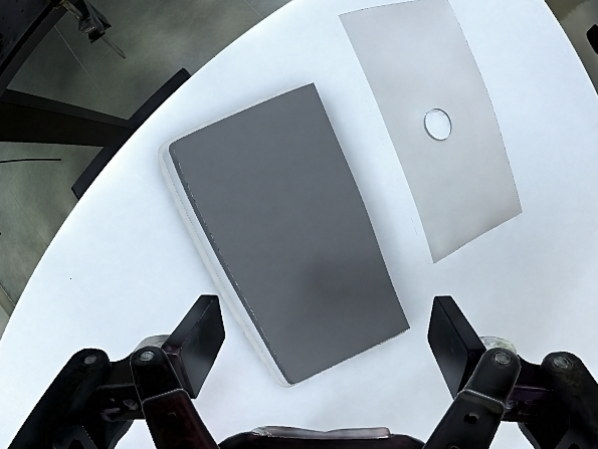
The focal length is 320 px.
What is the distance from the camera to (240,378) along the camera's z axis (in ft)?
0.69

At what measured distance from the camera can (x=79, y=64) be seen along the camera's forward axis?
908mm

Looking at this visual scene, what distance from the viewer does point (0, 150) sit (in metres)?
0.93

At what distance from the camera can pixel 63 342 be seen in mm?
196

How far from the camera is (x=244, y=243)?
0.559 feet

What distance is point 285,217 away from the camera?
17.0 cm

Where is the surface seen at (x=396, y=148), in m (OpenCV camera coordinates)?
(0.060, -0.048, 0.189)

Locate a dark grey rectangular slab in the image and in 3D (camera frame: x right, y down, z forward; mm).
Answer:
[306, 288], at (4, 36, 177)

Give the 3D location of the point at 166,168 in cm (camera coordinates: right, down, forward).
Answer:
(-7.7, -3.3, 17.3)

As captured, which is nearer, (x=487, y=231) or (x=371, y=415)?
(x=487, y=231)

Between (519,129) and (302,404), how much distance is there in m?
0.27

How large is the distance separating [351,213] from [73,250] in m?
0.19

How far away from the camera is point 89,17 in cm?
30.1

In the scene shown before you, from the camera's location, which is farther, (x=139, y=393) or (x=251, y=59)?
(x=251, y=59)

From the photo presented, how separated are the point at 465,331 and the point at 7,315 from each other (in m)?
1.61

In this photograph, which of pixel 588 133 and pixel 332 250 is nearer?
pixel 332 250

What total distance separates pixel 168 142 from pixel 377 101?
127mm

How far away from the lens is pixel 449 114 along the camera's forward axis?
18.6 cm
